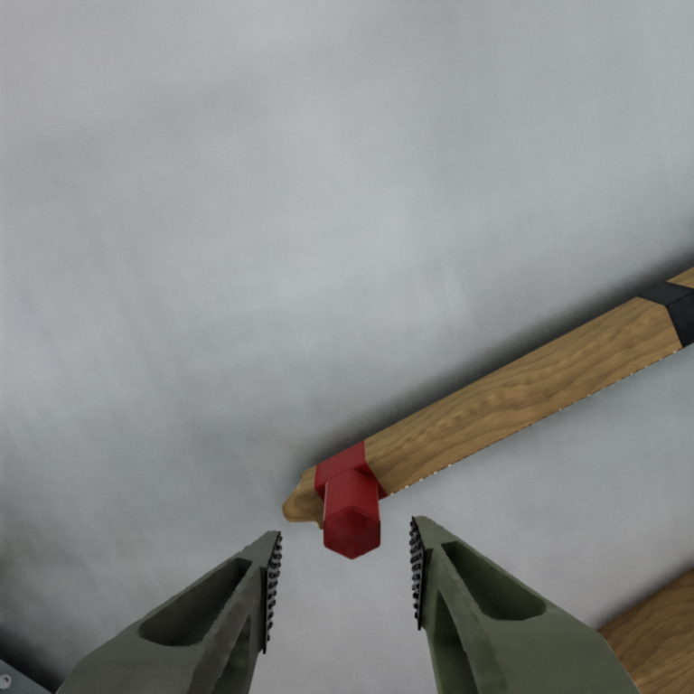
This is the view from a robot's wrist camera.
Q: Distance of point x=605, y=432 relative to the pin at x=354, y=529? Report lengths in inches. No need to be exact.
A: 4 in.
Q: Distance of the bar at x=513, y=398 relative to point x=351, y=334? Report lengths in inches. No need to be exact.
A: 2 in.
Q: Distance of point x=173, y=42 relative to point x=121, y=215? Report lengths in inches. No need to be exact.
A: 2 in.
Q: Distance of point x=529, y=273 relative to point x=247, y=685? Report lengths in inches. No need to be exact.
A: 6 in.
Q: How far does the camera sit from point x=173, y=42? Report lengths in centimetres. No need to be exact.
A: 15 cm.
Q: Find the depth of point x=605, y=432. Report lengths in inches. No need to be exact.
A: 7 in.
